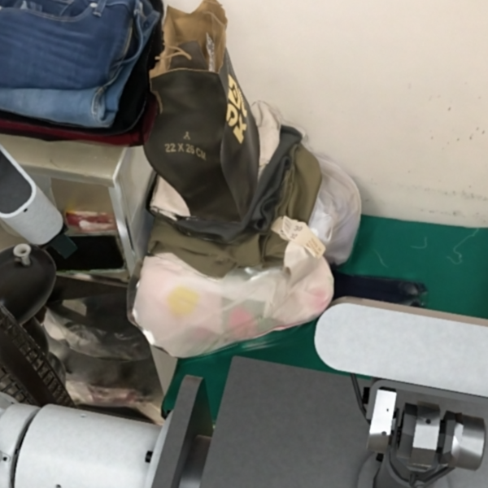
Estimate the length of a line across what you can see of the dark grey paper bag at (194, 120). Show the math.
Physical size: about 32.3 cm
Endpoints: (165, 15), (223, 221)
Apparent size = sqrt((223 - 165)^2 + (221 - 15)^2) = 214 px
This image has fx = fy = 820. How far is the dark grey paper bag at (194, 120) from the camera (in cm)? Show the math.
Distance from the camera = focal length * physical size / apparent size = 820 * 32.3 / 214 = 123.8 cm
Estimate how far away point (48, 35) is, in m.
1.119
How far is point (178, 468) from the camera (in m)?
0.665
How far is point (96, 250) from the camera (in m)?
1.400
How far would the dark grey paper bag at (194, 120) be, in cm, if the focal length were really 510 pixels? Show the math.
Distance from the camera = focal length * physical size / apparent size = 510 * 32.3 / 214 = 77.0 cm
